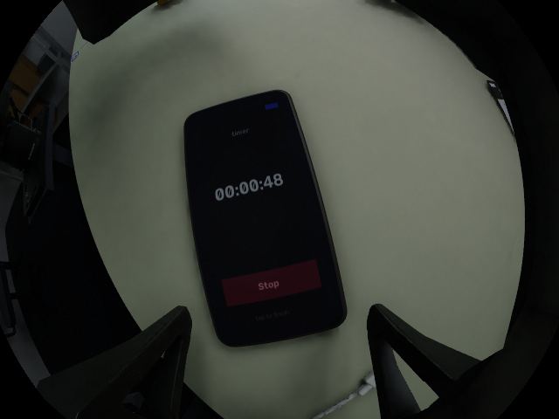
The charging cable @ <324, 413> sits 4 inches from the camera.
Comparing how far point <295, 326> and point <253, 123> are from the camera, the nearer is point <295, 326>.
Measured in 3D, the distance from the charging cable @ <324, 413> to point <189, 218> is 7 inches.
